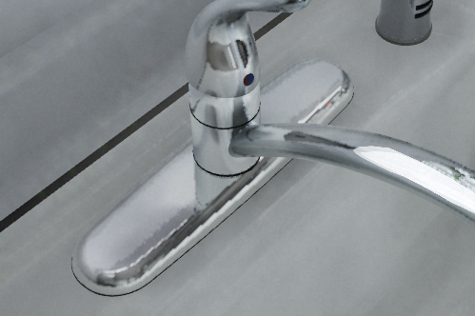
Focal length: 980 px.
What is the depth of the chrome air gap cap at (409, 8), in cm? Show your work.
True span ≈ 3.9 cm
Endpoints: (380, 6), (431, 10)
Span in the image = √((431 − 380)² + (10 − 6)²) = 51 px
Distance = focal length × true span ÷ span in the image = 980 × 3.9 ÷ 51 = 74.9 cm
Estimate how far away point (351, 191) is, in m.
0.69
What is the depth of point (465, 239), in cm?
86.0
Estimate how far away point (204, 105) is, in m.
0.60
